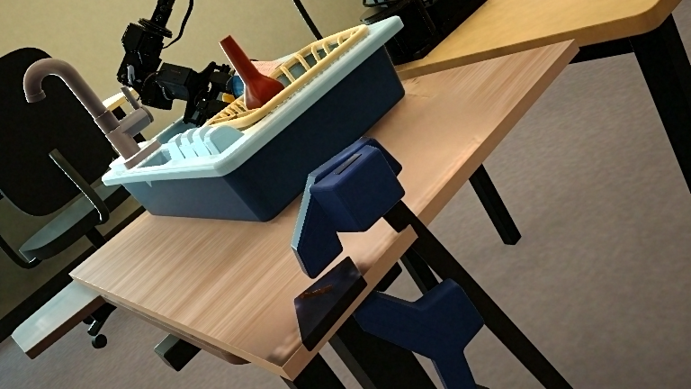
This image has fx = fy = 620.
Prompt: Distance of the light blue toy sink at pixel [180, 169] from camera < 12 inches? Write 1 for yes and 0 for no.
Response: 0

Prompt: distance from camera to the grey faucet spout at pixel [89, 98]? I need it in inches.
Response: 29.6 inches

Prompt: Ranking the yellow dish rack at pixel [355, 35] and the point at [305, 385] by distance from the camera, which comes out farther?
Response: The point at [305, 385]

Prompt: How much farther from the viewer is the reddish-brown bottle at pixel [259, 91] than the blue clamp at pixel [416, 325]? I need it in inches.
Response: 6.6 inches

Prompt: Estimate depth: the point at [175, 123]. I need it in inches.
Response: 35.3 inches

Prompt: How far is the blue clamp at pixel [416, 325] away from the grey faucet spout at pixel [89, 98]? I need it in inches.
Response: 20.3 inches

